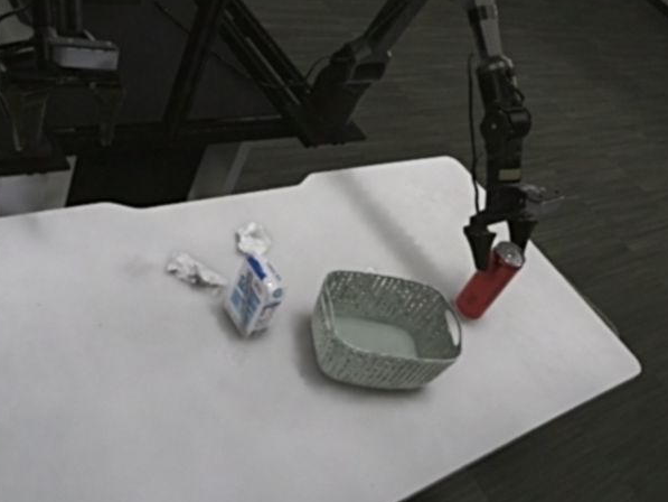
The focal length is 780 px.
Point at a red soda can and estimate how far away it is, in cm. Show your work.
Location: (508, 262)
Edge pixels: (462, 316), (516, 245)
Size in pixels = √((516 − 462)² + (316 − 245)²) = 89 px
True size ≈ 15.4 cm
Depth = focal length × true size / size in pixels = 780 × 15.4 / 89 = 135.0 cm
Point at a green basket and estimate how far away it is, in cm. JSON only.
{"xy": [341, 351], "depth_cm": 106.5}
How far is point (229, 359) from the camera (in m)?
1.077
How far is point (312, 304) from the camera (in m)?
1.216
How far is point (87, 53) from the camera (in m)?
0.892
